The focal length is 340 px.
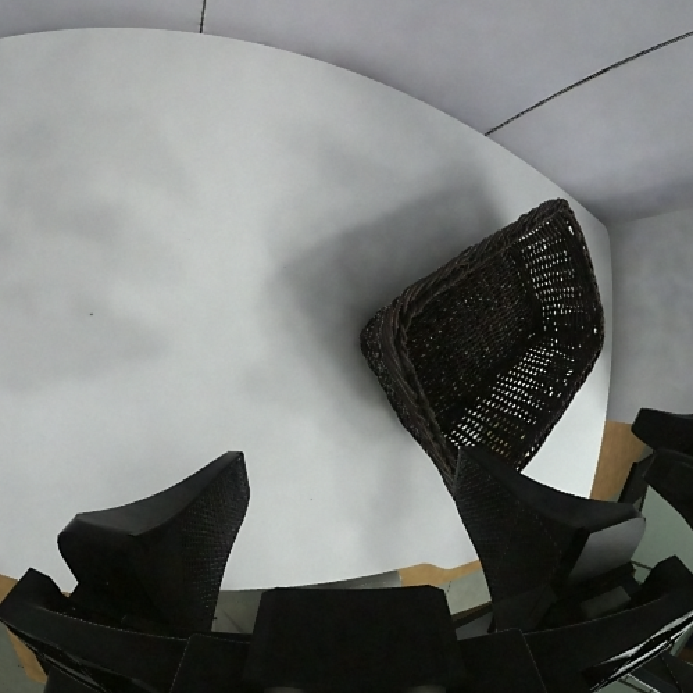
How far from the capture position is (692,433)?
164mm

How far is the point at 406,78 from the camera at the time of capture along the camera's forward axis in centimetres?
31.6

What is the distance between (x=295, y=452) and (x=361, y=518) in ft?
0.345

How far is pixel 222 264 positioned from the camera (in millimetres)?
262

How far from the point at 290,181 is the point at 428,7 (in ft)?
0.758

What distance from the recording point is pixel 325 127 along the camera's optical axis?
295mm

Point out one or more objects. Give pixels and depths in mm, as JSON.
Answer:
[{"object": "dark brown woven basket", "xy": [417, 406], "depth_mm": 213}]

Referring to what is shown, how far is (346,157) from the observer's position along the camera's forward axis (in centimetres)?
30.4

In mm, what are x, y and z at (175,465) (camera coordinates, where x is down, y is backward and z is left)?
(99, -246, 142)

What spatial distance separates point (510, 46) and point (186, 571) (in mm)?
456

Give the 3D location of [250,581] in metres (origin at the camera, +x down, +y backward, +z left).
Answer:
(0.229, -0.269, 0.094)

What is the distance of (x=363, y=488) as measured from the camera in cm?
31.5

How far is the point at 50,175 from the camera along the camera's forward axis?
0.192 m

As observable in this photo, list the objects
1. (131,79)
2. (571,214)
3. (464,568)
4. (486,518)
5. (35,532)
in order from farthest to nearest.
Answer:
(464,568) > (571,214) > (131,79) > (35,532) > (486,518)

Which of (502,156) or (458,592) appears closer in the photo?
(502,156)

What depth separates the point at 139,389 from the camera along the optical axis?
23.6 cm

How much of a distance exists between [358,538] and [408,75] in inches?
20.63
